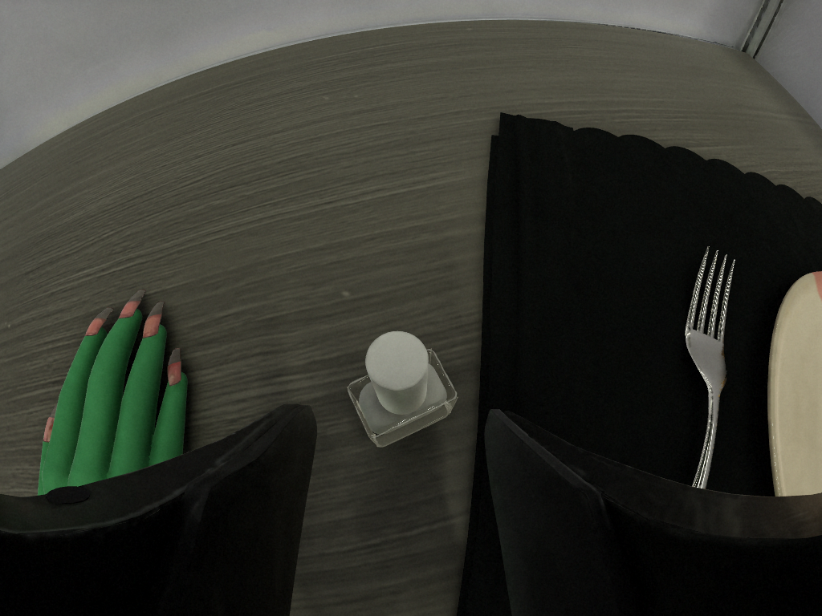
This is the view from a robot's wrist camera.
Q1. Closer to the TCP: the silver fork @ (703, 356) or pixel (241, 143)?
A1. The silver fork @ (703, 356) is the closer one.

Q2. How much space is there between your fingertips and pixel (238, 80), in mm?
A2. I'd put it at 302 mm.

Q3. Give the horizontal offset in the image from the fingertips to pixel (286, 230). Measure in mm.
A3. Should be 60 mm left.

